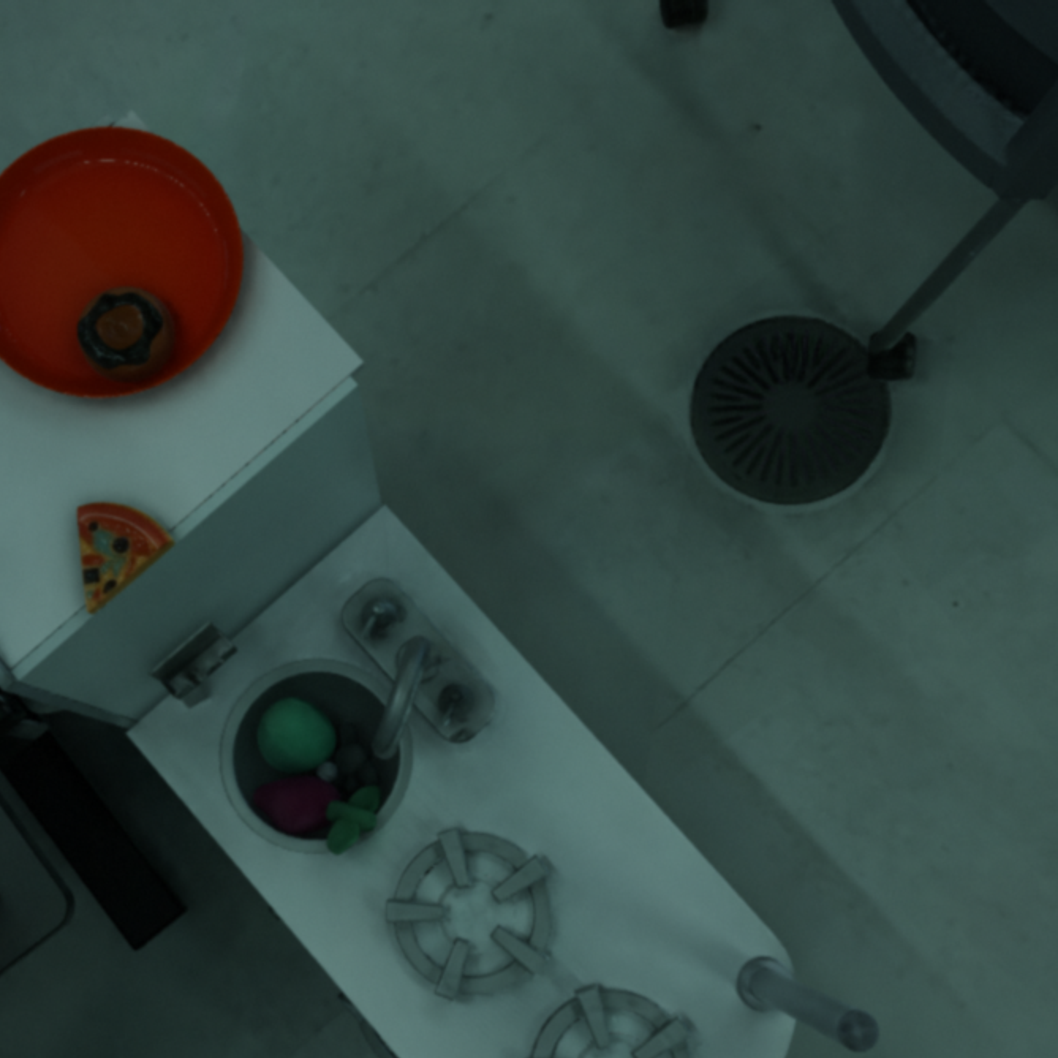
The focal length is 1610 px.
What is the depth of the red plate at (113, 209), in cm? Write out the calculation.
Physical span ~ 17.9 cm
Opposite edges: (42, 142), (162, 382)
Span in pixels = sqrt((162 - 42)**2 + (382 - 142)**2) = 268 px
Depth = focal length * physical span / span in pixels = 1610 * 17.9 / 268 = 107.5 cm
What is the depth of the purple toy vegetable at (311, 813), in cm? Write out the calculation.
Physical span ~ 10.7 cm
Opposite edges: (256, 805), (376, 823)
Span in pixels = sqrt((376 - 256)**2 + (823 - 805)**2) = 121 px
Depth = focal length * physical span / span in pixels = 1610 * 10.7 / 121 = 142.4 cm
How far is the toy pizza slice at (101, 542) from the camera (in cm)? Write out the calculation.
Physical span ~ 5.6 cm
Opposite edges: (77, 513), (134, 580)
Span in pixels = sqrt((134 - 77)**2 + (580 - 513)**2) = 88 px
Depth = focal length * physical span / span in pixels = 1610 * 5.6 / 88 = 102.5 cm
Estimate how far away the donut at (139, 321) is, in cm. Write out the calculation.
Physical span ~ 6.2 cm
Opposite edges: (77, 334), (175, 334)
Span in pixels = 175 - 77 = 98 px
Depth = focal length * physical span / span in pixels = 1610 * 6.2 / 98 = 101.9 cm
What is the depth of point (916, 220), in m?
1.87
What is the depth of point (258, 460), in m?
1.03
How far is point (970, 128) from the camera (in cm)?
140.8
